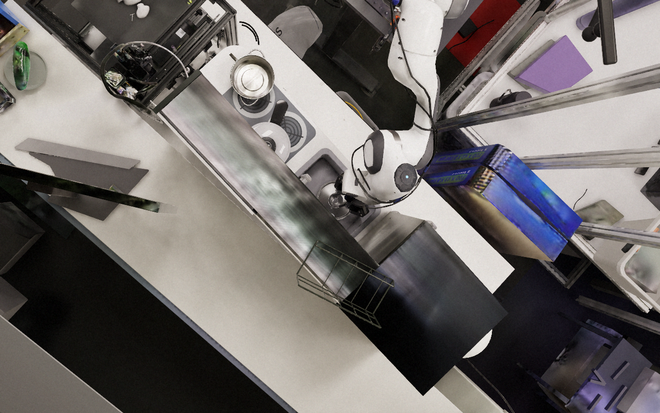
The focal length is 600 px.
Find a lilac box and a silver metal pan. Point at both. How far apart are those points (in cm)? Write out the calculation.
Lilac box: pixel (561, 57), depth ≈ 240.7 cm
Silver metal pan: pixel (251, 67), depth ≈ 169.2 cm
Gap in the image plane ≈ 116.3 cm
Depth gap = 240.7 - 169.2 = 71.5 cm
Straight-line distance = sqrt(gap in the image plane^2 + depth gap^2) = sqrt(116.3^2 + 71.5^2) = 136.5 cm
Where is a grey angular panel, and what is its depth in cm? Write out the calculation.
Position in the image: (79, 180)
Opposite edges: (83, 214), (96, 151)
Size in the image = sqrt((96 - 83)^2 + (214 - 151)^2) = 64 px
Real size ≈ 18.0 cm
Depth = focal length * real size / size in the image = 600 * 18.0 / 64 = 168.8 cm
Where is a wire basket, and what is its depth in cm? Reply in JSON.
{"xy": [356, 267], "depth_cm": 132.6}
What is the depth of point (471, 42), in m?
3.206
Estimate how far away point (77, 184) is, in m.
1.265
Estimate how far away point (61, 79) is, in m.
1.672
